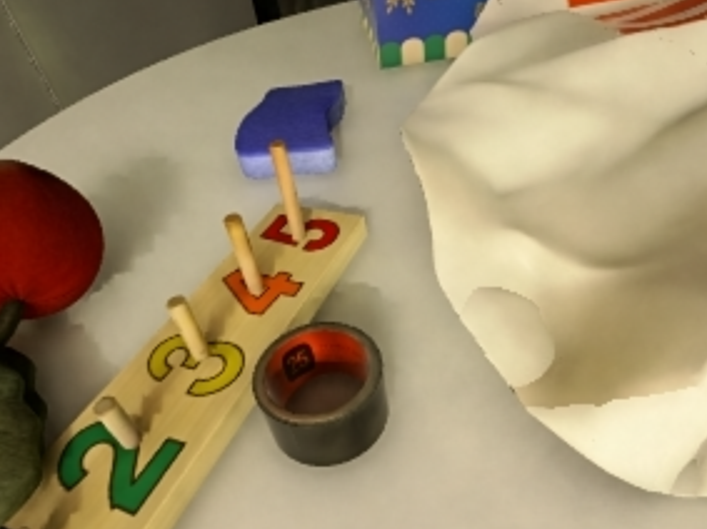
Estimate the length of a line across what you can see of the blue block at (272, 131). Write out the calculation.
True size ≈ 6.8 cm
Endpoints: (237, 134), (334, 126)
Size in the image = √((334 - 237)² + (134 - 126)²) = 97 px
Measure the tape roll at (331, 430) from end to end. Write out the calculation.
True size ≈ 5.3 cm
Endpoints: (295, 327), (355, 458)
Size in the image = √((355 - 295)² + (458 - 327)²) = 144 px
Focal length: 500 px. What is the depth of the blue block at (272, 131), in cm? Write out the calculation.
Distance = focal length × true size / size in the image = 500 × 6.8 / 97 = 35.1 cm
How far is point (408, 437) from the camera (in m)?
0.180
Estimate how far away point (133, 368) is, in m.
0.201
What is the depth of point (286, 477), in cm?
17.4
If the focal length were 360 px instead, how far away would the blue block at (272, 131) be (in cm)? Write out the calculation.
Distance = focal length × true size / size in the image = 360 × 6.8 / 97 = 25.2 cm
